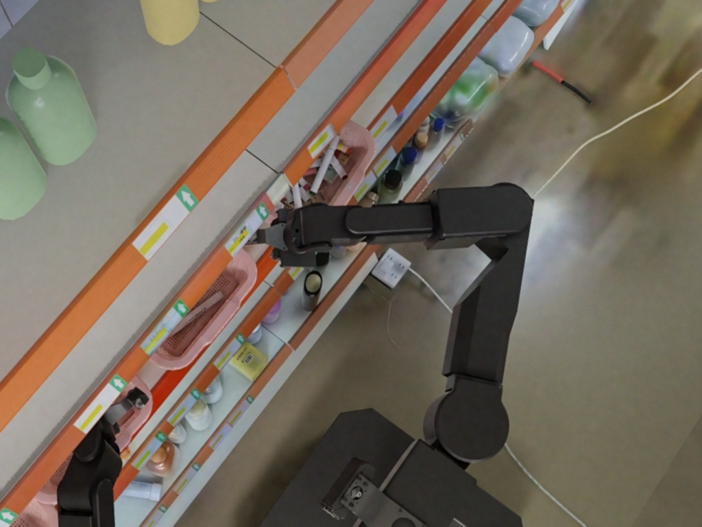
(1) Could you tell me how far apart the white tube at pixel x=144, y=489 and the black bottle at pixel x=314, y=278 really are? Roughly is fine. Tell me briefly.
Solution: Approximately 0.7 m.
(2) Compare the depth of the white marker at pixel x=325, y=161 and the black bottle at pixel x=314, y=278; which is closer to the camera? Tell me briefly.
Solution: Should be the white marker.
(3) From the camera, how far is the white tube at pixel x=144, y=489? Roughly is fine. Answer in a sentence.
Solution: The white tube at pixel x=144, y=489 sits about 2.6 m away.
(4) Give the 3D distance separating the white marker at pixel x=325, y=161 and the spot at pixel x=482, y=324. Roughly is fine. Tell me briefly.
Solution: 0.5 m
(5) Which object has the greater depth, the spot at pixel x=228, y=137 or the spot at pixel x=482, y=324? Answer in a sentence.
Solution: The spot at pixel x=482, y=324 is deeper.
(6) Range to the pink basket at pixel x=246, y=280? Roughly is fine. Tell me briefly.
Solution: Maybe 1.8 m.
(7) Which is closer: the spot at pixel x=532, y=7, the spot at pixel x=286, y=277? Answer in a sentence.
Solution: The spot at pixel x=286, y=277 is in front.
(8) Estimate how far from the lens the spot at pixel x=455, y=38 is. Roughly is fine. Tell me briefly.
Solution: Somewhere near 2.1 m.
